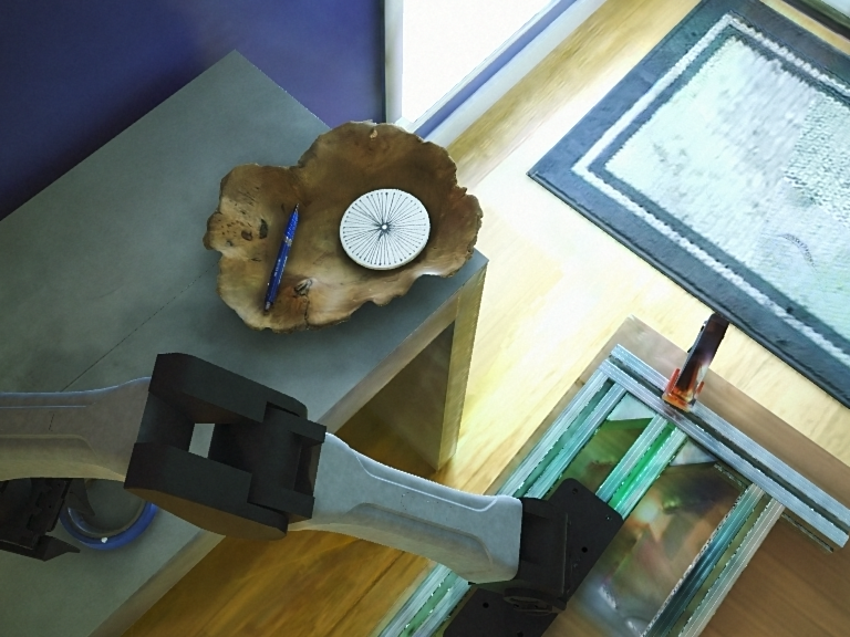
the white round coaster - width - 10.4 cm
the blue tape roll at (76, 530)-the white round coaster closer to camera - The blue tape roll
estimated depth of the brown bowl - 109.2 cm
